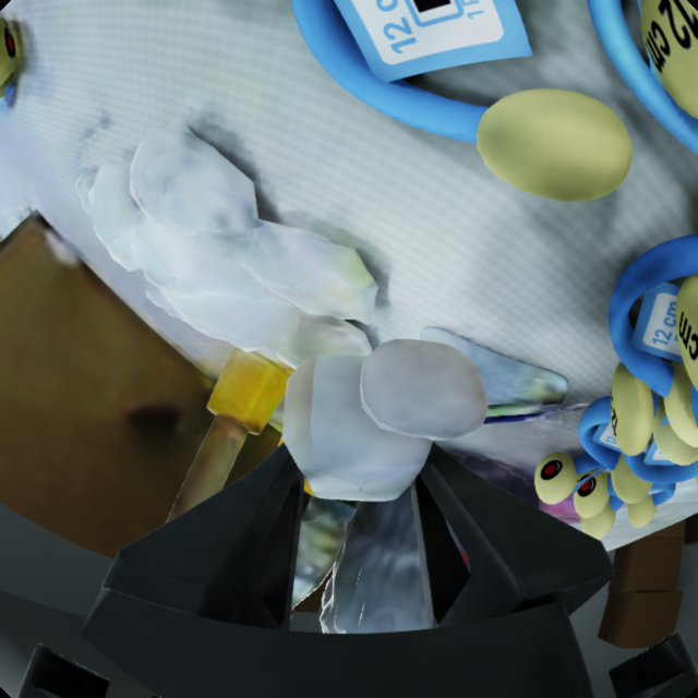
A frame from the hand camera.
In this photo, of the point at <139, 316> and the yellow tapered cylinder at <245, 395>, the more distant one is the point at <139, 316>.
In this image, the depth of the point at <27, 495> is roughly 21.7 centimeters.
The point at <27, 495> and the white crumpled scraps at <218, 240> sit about 36.3 centimeters from each other.
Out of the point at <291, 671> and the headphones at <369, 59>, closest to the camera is the point at <291, 671>.
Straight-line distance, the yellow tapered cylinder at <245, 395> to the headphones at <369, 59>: 26.0 centimeters.
